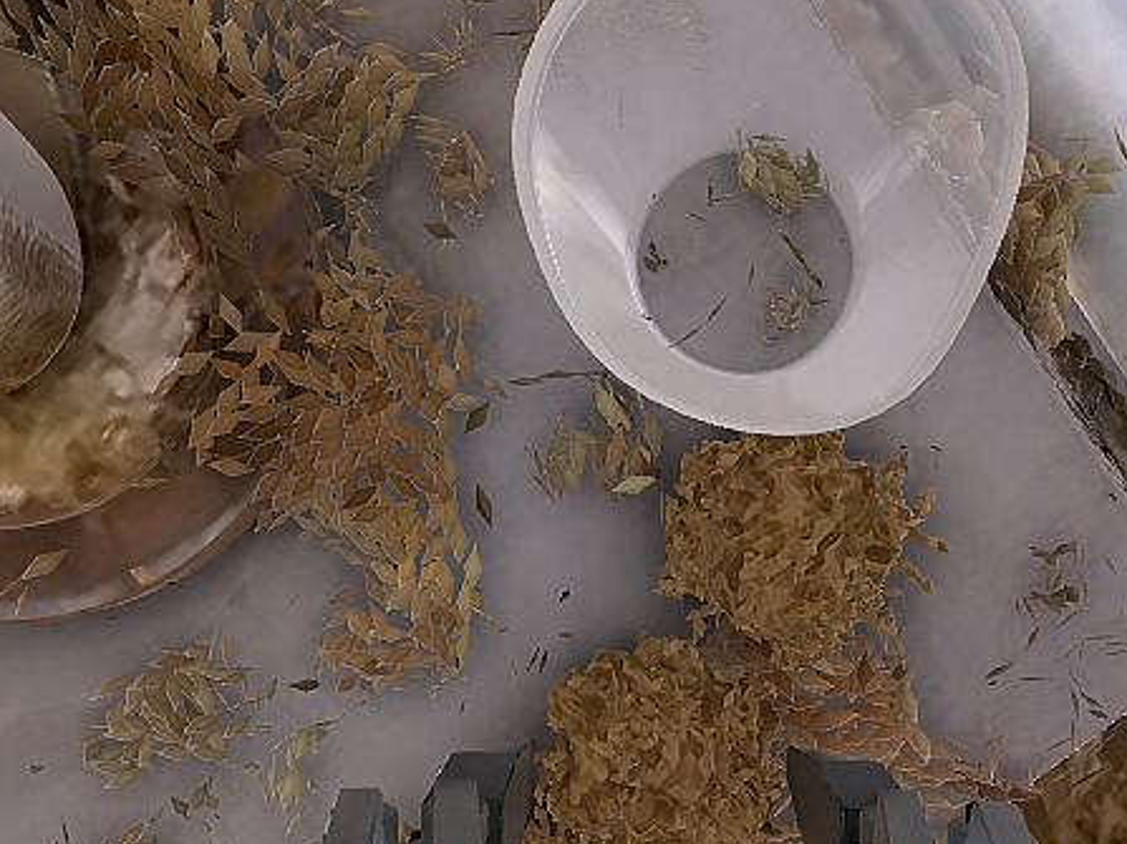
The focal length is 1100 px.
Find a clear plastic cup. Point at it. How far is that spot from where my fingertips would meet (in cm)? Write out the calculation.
Where the fingertips would meet: pixel (661, 755), depth ≈ 23.5 cm
Clear plastic cup: pixel (888, 39), depth ≈ 18.4 cm
Ahead = object depth - fingertip depth = 18.4 - 23.5 = -5.1 cm
Right of the fingertips ≈ 3.8 cm
Down from the fingertips ≈ -13.0 cm
Straight-line distance = sqrt(ahead^2 + right^2 + down^2) = sqrt((-5.1)^2 + 3.8^2 + (-13.0)^2) = 14.5 cm
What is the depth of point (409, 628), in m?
0.239
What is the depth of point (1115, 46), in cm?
26.7
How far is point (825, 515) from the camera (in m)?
0.215
